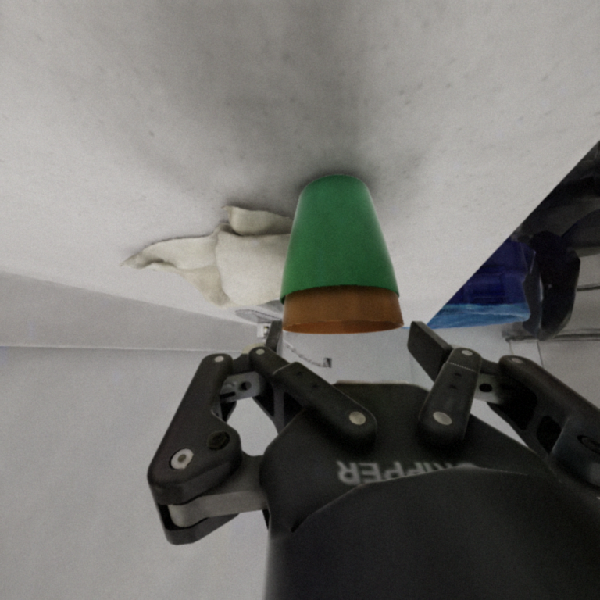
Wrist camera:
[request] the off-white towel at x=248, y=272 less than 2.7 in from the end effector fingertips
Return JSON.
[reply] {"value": false}
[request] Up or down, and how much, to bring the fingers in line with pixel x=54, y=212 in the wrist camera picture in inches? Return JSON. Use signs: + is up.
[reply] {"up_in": 3.0}
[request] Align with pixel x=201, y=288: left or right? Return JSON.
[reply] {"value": "left"}
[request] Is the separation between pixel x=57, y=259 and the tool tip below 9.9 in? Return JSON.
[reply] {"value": false}
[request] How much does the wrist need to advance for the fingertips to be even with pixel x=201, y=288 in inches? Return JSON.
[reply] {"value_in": 5.6}
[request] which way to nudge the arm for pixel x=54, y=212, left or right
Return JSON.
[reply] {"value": "left"}
